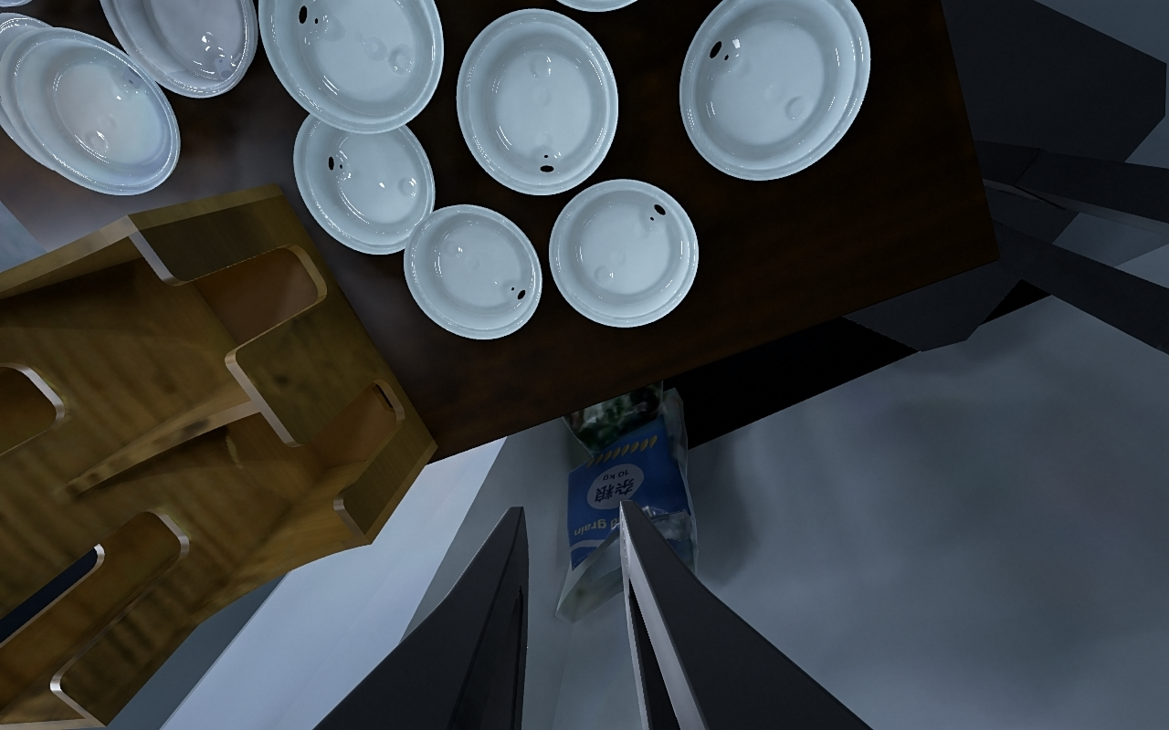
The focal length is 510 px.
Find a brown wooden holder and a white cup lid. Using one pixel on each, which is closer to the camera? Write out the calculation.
Brown wooden holder: at (169, 361), depth ≈ 35.3 cm
White cup lid: at (795, 58), depth ≈ 26.1 cm
Depths: 26.1 < 35.3
Closer: white cup lid
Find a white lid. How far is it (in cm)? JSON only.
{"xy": [74, 80], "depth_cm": 30.8}
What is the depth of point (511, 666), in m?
0.087
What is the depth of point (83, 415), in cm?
30.1
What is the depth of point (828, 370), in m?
1.452
